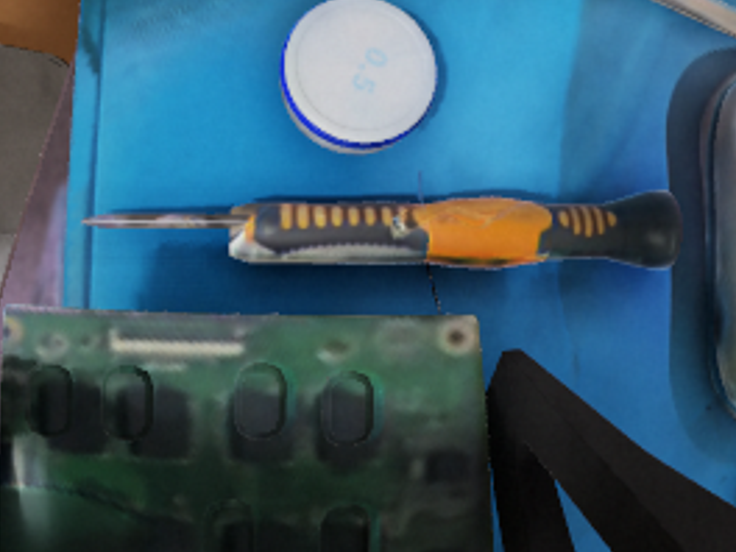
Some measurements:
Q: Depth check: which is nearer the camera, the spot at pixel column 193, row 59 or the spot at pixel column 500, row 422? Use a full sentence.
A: In the depth comparison of the spot at pixel column 193, row 59 and the spot at pixel column 500, row 422, the closer one is the spot at pixel column 500, row 422.
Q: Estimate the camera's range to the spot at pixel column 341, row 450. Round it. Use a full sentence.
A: The camera is separated from the spot at pixel column 341, row 450 by 5 in.
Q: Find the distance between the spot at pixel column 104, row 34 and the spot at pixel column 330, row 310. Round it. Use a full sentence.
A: The spot at pixel column 104, row 34 and the spot at pixel column 330, row 310 sit about 3 in from each other.
